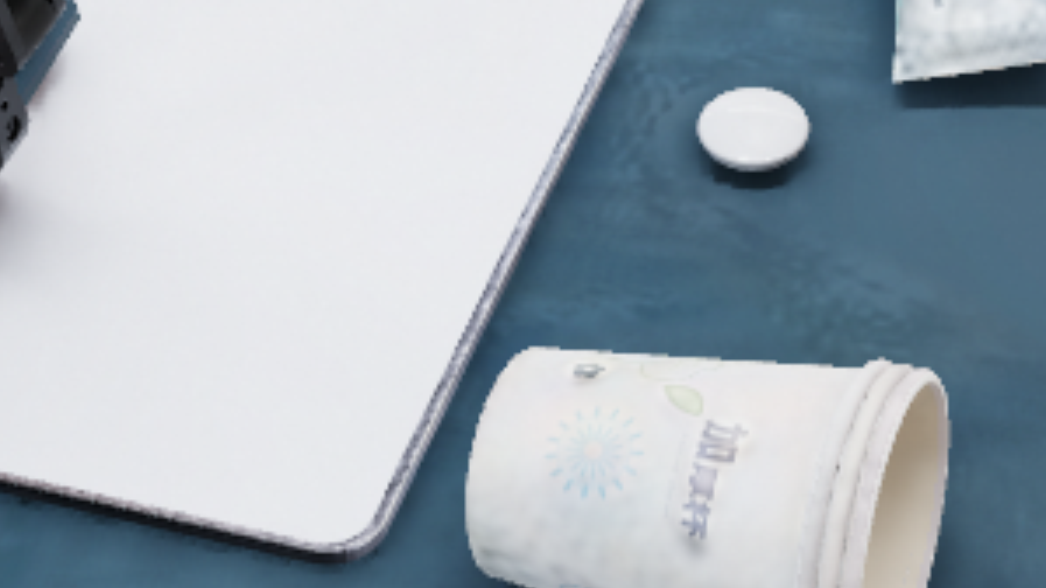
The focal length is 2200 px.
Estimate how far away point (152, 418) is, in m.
0.53
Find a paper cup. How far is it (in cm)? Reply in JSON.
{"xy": [848, 460], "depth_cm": 43.7}
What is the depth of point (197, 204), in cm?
57.4
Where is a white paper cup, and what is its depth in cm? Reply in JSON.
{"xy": [641, 537], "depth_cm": 45.2}
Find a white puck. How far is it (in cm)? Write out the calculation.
Position in the image: (750, 113)
Opposite edges: (696, 129), (807, 129)
Apparent span = 807 - 696 = 111 px
Real span ≈ 3.0 cm
Depth = focal length × real span / apparent span = 2200 × 3.0 / 111 = 59.5 cm
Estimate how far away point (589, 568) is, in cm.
46.2
